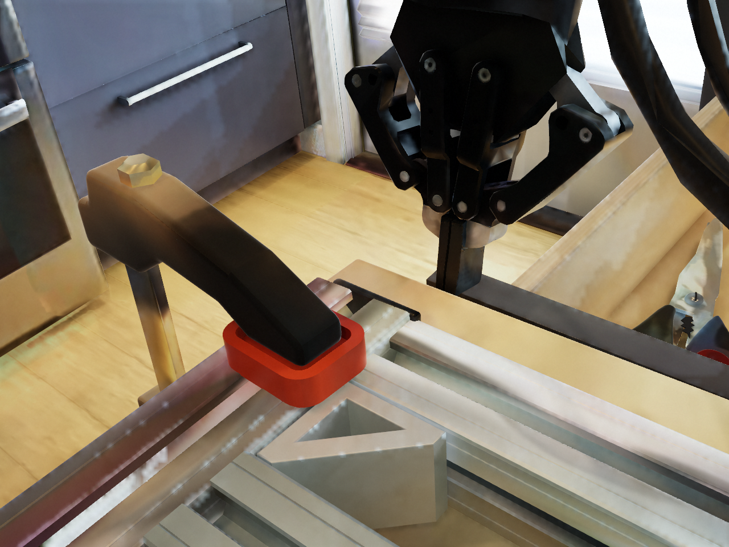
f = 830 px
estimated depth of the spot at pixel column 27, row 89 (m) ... 1.4
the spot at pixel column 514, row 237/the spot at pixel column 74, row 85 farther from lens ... spot at pixel column 514, row 237
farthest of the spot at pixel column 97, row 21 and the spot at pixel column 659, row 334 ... spot at pixel column 97, row 21
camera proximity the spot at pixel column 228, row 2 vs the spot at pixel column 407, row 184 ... spot at pixel column 407, row 184
